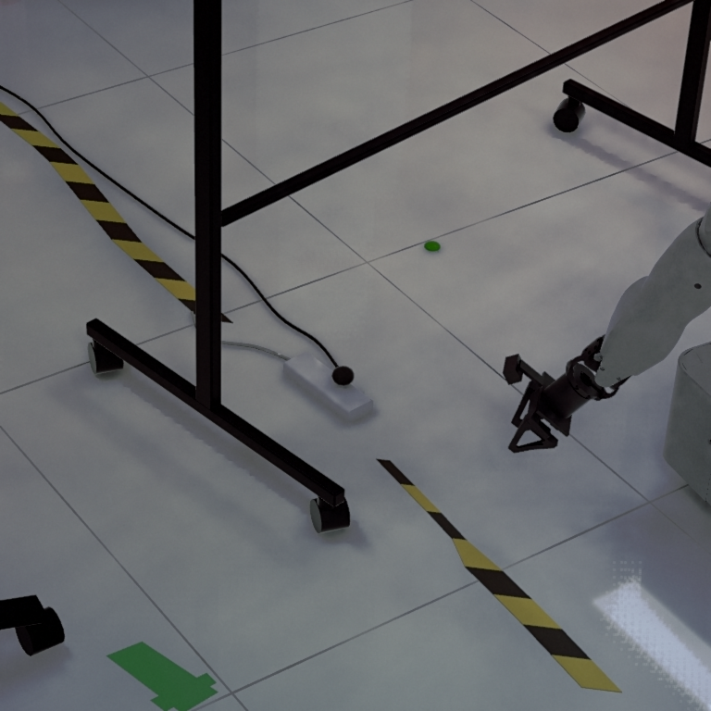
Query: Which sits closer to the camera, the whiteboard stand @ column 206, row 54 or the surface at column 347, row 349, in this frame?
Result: The whiteboard stand @ column 206, row 54 is closer to the camera.
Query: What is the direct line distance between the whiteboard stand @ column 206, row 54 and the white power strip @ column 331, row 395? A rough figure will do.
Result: They're about 0.8 m apart.
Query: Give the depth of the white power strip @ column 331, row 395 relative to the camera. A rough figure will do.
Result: Maybe 3.7 m.
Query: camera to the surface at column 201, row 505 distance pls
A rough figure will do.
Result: Its depth is about 3.5 m.
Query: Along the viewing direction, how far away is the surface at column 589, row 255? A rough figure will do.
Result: Depth: 4.1 m.
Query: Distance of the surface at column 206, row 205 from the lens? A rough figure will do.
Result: It's about 3.3 m away.
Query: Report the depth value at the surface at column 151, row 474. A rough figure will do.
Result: It's about 3.5 m away.
